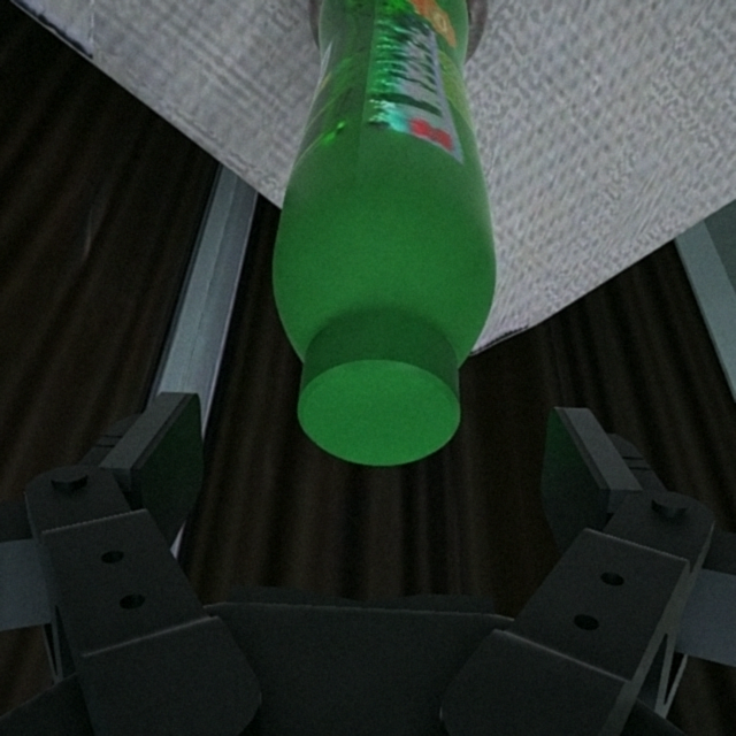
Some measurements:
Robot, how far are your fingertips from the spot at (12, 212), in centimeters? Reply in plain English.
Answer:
That's about 41.2 centimetres.
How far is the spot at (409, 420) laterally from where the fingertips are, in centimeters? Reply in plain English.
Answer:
Estimate: 0.8 centimetres right.
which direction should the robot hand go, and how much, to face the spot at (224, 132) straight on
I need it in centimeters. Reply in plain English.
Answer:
10.0 centimetres left and 5.1 centimetres up, roughly.
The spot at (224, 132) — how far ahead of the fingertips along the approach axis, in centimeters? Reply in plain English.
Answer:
34.6 centimetres.
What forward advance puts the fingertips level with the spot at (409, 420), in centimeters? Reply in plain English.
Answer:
3.0 centimetres more.
